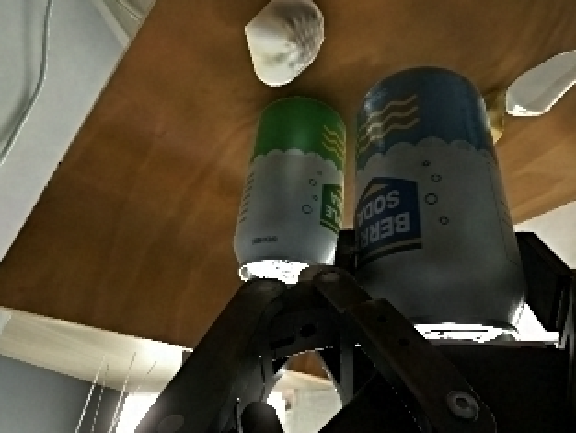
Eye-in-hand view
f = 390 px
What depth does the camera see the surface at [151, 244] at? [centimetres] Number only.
39.3
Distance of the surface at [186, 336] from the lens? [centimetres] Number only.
37.9
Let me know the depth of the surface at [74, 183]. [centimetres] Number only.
35.4
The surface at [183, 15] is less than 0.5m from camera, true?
Yes
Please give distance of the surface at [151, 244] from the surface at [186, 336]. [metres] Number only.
0.091
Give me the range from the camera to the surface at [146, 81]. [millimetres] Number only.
275
